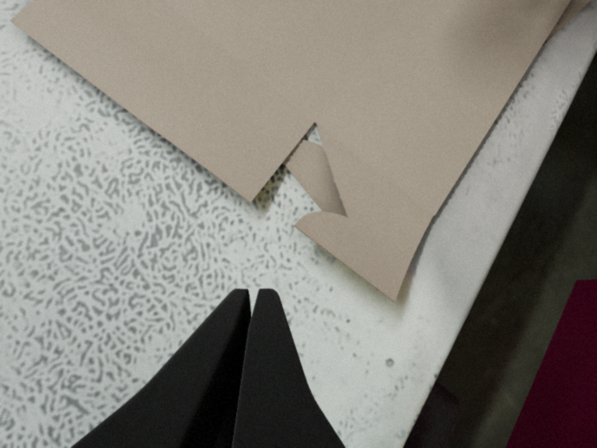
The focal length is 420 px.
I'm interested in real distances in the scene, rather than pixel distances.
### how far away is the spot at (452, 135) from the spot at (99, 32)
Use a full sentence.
Taking depth into account, the spot at (99, 32) and the spot at (452, 135) are 18.3 centimeters apart.

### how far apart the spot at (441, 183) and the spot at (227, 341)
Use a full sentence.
The distance of the spot at (441, 183) from the spot at (227, 341) is about 19.0 centimeters.

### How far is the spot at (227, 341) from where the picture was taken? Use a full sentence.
The photo places the spot at (227, 341) at a depth of 5.7 centimeters.

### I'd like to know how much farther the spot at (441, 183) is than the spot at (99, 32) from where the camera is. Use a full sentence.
Measured from the camera, the spot at (441, 183) sits behind the spot at (99, 32) by 3.2 centimeters.

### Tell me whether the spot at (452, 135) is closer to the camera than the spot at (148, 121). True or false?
false

